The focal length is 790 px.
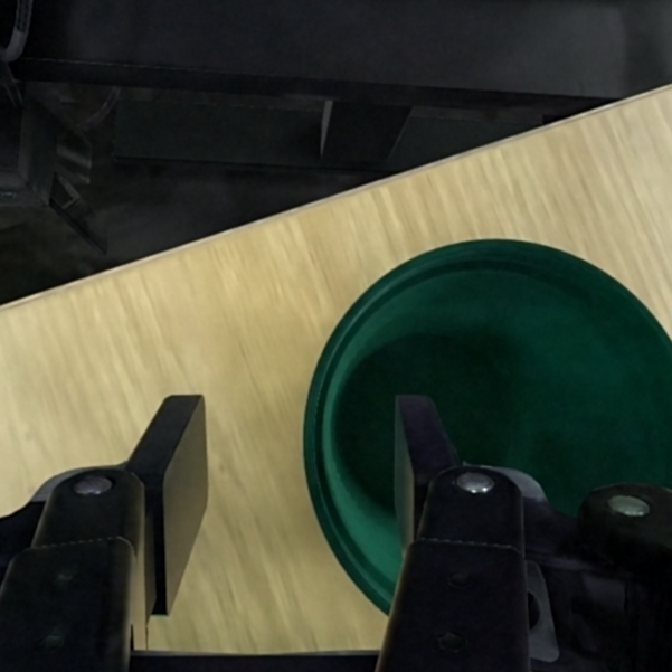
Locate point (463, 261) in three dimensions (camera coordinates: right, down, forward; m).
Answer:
(0.026, -0.015, 0.159)

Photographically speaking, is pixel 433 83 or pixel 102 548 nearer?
pixel 102 548

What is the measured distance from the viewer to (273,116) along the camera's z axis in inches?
35.71

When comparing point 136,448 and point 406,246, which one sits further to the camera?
point 406,246

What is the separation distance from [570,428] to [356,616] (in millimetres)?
79

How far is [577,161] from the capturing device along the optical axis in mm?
242

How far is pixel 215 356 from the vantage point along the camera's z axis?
228 millimetres

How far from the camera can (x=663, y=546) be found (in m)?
0.089

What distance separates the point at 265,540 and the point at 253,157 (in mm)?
730

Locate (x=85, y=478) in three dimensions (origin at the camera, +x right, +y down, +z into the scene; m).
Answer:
(-0.033, 0.018, 0.107)

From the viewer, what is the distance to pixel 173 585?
4.78 inches

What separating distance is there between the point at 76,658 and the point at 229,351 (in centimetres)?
16.5

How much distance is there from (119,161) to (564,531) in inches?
34.65

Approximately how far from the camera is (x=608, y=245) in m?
0.240

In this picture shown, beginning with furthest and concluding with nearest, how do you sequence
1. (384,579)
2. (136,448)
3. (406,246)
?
(406,246)
(384,579)
(136,448)

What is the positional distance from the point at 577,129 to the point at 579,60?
1.91 inches

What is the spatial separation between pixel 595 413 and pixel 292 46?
0.162 m

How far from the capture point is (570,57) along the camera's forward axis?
0.902 ft

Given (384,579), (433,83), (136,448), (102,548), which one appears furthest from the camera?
(433,83)

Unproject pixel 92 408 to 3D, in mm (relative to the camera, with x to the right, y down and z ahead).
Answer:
(-68, 20, 224)

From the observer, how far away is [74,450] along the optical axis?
0.730 ft

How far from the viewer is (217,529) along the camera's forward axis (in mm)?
224
